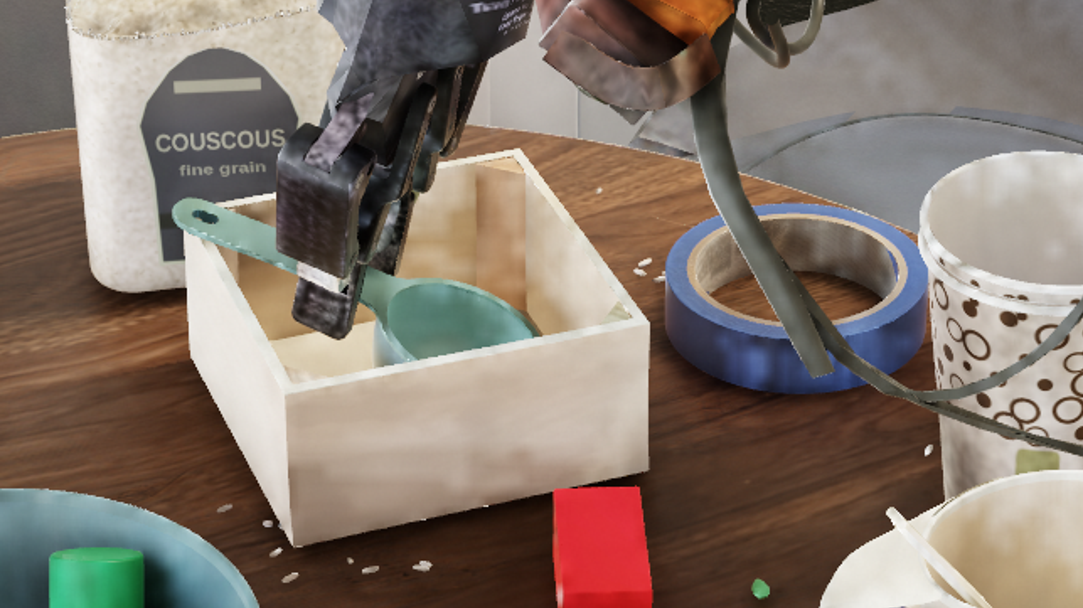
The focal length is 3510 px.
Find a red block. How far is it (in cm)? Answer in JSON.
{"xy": [593, 586], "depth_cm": 113.3}
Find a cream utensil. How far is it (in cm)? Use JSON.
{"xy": [955, 576], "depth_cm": 100.4}
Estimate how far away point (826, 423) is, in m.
1.266
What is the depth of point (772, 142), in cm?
277.2
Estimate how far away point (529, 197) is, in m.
1.295
